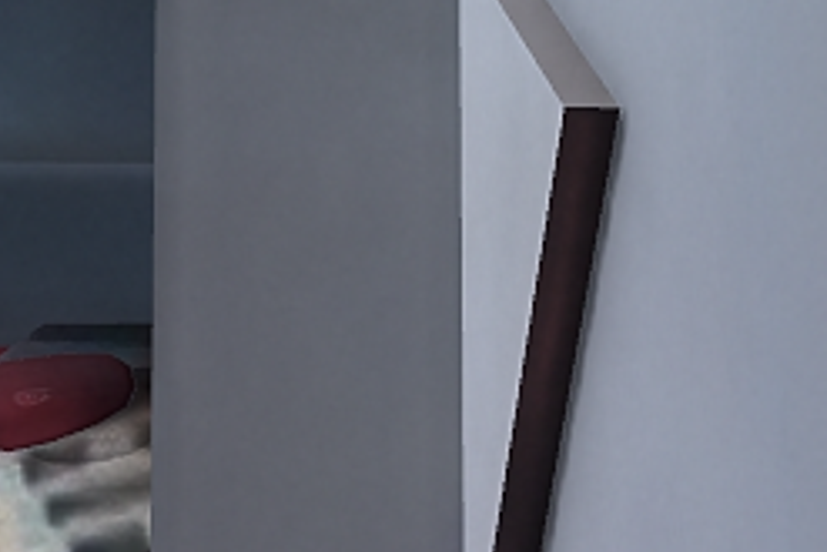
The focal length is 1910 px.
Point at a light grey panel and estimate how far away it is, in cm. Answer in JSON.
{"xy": [303, 98], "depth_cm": 7.6}
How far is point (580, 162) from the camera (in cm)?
40.5
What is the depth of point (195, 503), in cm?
7.4
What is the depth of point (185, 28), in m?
0.076
